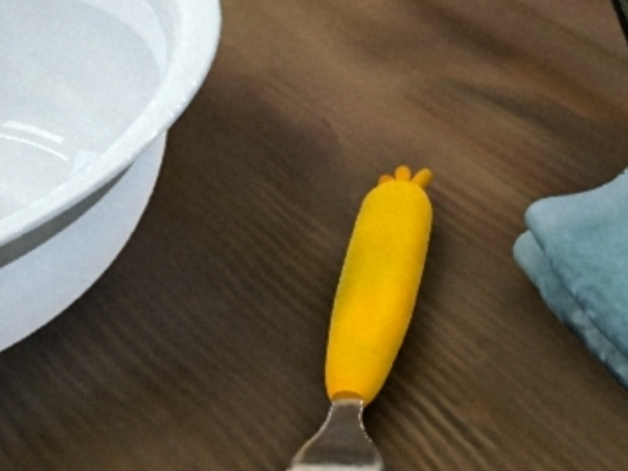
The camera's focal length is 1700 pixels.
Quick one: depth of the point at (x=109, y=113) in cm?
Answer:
approximately 53 centimeters
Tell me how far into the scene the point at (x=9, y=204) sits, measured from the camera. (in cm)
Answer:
approximately 53 centimeters
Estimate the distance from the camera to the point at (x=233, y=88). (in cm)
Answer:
approximately 57 centimeters
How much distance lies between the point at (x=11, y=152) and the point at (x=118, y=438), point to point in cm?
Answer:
approximately 13 centimeters
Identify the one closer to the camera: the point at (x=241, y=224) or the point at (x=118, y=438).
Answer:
the point at (x=118, y=438)
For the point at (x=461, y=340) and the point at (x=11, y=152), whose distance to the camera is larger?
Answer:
the point at (x=11, y=152)
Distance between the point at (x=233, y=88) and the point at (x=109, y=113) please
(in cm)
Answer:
approximately 6 centimeters
